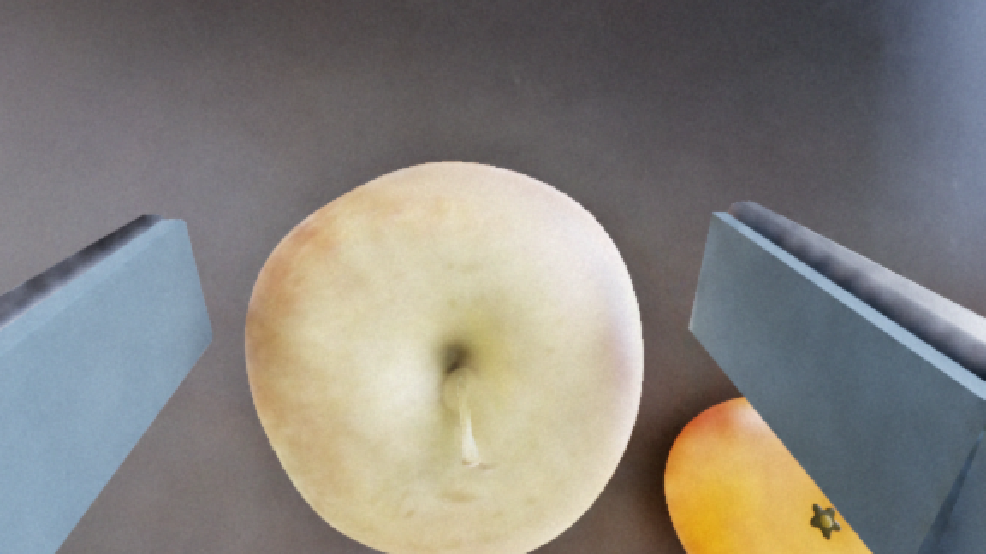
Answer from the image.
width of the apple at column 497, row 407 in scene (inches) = 3
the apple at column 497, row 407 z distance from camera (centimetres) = 8
